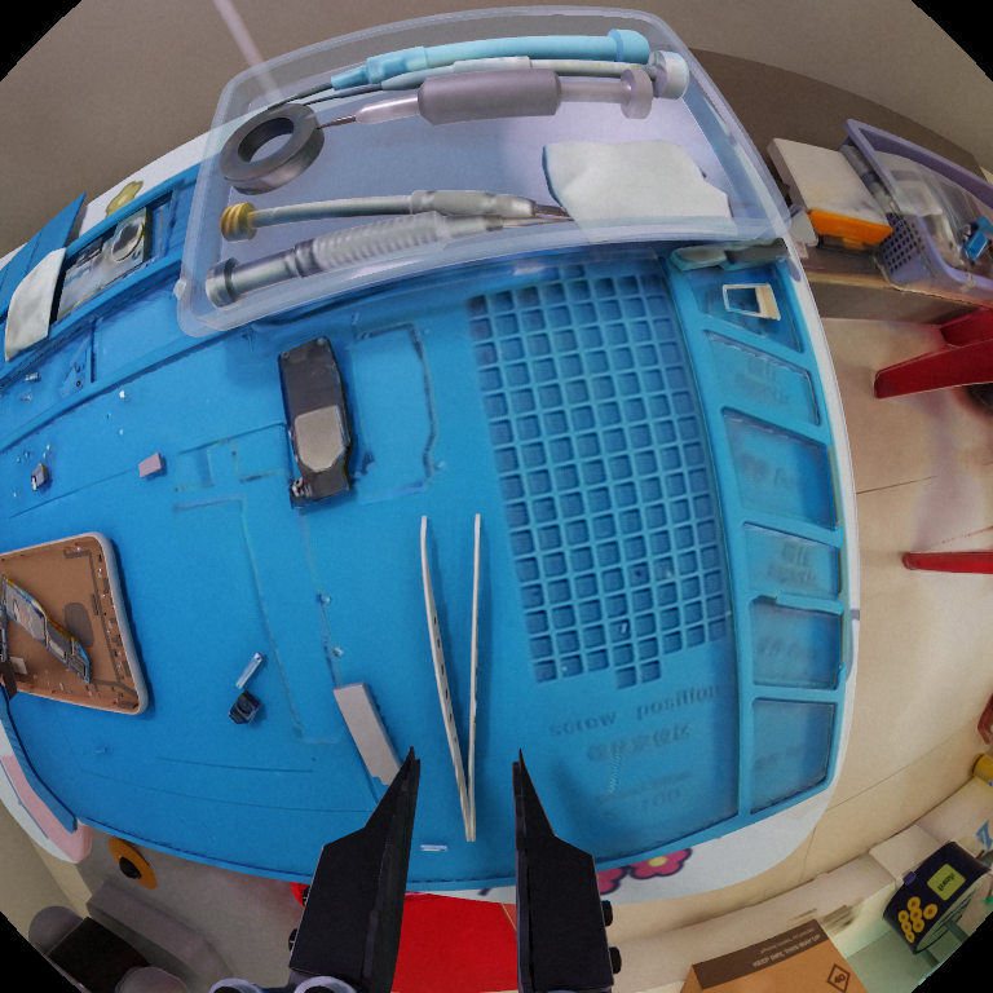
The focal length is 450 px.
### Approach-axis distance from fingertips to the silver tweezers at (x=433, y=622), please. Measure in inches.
1.2 inches

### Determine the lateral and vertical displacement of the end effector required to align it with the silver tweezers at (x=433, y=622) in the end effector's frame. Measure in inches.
Left by 0.4 inches, then up by 0.8 inches

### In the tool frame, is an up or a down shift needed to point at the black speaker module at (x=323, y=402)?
Up

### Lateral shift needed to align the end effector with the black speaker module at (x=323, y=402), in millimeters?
Left by 43 millimeters

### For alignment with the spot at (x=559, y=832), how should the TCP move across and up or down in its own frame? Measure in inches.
Right by 1.2 inches, then down by 2.5 inches

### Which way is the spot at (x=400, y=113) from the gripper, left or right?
Left

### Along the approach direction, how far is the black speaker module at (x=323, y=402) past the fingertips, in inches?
2.0 inches

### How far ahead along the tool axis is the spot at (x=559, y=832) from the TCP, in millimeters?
15 millimeters

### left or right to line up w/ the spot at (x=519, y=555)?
Right

